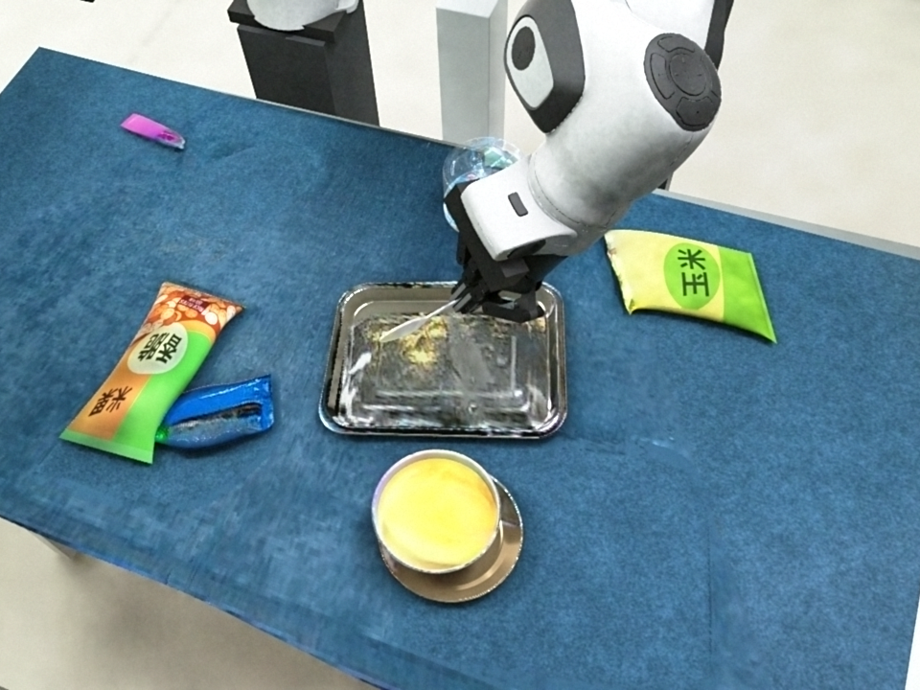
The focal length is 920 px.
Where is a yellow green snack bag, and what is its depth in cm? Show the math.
Pixel: (652, 273)
Edge pixels: (612, 267), (763, 297)
Span in the image = √((763 - 612)² + (297 - 267)²) = 154 px
Physical span ≈ 16.3 cm
Distance = focal length · physical span / span in the image = 920 · 16.3 / 154 = 97.4 cm
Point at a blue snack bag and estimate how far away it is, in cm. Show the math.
Pixel: (230, 413)
Edge pixels: (158, 426), (273, 404)
Span in the image = √((273 - 158)² + (426 - 404)²) = 117 px
Physical span ≈ 12.6 cm
Distance = focal length · physical span / span in the image = 920 · 12.6 / 117 = 99.1 cm
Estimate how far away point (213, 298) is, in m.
1.07
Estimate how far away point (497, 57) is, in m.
1.34
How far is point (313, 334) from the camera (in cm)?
105.1
